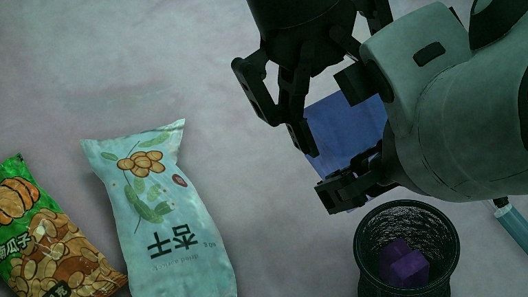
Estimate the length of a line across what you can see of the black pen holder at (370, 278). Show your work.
Real size ≈ 9.1 cm
Opposite edges: (352, 248), (460, 248)
Size in the image = 460 - 352 = 108 px
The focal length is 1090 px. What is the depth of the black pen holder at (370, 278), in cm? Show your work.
Depth = focal length × real size / size in the image = 1090 × 9.1 / 108 = 91.8 cm
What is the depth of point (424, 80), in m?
0.695
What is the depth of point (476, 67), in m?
0.615
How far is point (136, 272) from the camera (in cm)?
101.9
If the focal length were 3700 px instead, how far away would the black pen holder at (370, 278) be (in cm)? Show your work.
Depth = focal length × real size / size in the image = 3700 × 9.1 / 108 = 311.8 cm
